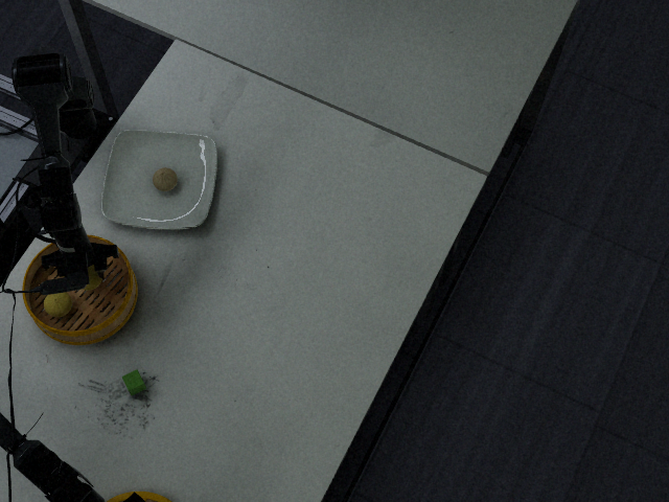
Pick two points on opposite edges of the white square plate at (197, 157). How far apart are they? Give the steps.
Physical size ≈ 23.6 cm
Edges: (105, 174), (214, 186)
Size in pixels = √((214 - 105)² + (186 - 174)²) = 110 px
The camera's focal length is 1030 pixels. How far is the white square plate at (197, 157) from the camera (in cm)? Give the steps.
Depth = focal length × physical size / size in pixels = 1030 × 23.6 / 110 = 221.0 cm
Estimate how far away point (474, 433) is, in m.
2.774
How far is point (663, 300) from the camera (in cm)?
294.9
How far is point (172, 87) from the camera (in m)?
2.323
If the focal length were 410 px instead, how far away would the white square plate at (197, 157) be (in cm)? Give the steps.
Depth = focal length × physical size / size in pixels = 410 × 23.6 / 110 = 88.0 cm
